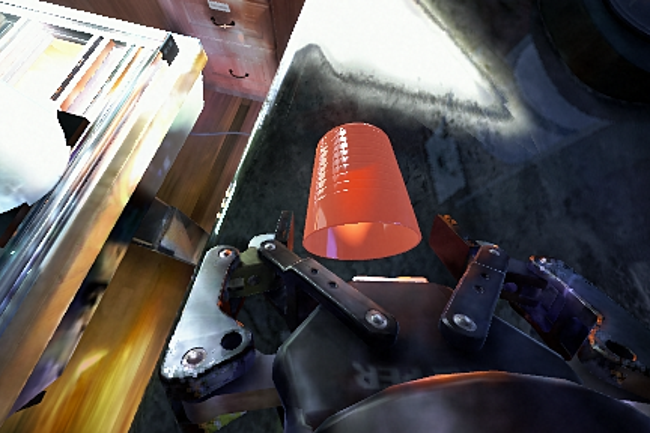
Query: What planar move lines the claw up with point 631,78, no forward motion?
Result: right: 10.5 in and up: 3.6 in
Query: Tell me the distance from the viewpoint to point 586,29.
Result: 10.0 in
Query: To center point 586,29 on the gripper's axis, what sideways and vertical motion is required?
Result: right: 9.5 in and up: 5.4 in
